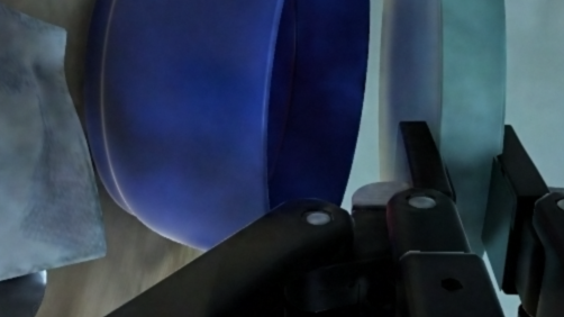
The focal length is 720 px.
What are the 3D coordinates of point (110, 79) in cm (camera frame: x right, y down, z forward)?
(-4.1, -1.9, 16.9)

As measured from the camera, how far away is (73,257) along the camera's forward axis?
0.137 metres

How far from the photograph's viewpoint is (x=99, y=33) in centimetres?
17.3

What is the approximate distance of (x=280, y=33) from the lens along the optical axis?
254mm

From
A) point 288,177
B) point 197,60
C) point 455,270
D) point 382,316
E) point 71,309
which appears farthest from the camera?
point 288,177

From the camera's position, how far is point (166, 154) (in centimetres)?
16.7

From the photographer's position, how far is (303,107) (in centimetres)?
25.8

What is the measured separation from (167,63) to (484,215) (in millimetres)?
77

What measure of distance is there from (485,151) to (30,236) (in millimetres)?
90

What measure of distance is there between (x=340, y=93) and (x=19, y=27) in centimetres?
13.9

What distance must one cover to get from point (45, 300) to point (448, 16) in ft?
0.379

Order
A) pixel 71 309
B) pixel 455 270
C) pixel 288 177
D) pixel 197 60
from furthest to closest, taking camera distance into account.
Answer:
pixel 288 177
pixel 71 309
pixel 197 60
pixel 455 270

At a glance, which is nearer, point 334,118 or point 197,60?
point 197,60

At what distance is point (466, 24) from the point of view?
0.145 metres

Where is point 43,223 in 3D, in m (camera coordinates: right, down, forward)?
(-0.043, 0.012, 0.130)

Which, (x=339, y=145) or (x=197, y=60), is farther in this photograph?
(x=339, y=145)

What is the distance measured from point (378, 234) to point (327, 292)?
1.4 centimetres

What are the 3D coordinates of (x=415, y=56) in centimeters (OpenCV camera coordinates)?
(3.3, -2.5, 17.8)

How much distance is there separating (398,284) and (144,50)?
0.288ft

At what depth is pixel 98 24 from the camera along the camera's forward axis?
174 mm

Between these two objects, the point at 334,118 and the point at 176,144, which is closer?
the point at 176,144

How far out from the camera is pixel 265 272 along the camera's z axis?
10.5 centimetres

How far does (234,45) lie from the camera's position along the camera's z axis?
155 mm
